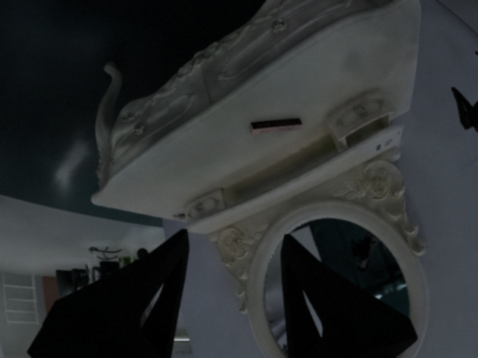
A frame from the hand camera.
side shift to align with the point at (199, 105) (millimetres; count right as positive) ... -94
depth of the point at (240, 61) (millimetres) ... 454
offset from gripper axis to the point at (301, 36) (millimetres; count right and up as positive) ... 110, 146
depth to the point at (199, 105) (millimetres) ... 488
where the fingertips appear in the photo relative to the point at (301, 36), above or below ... below
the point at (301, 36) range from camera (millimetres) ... 366
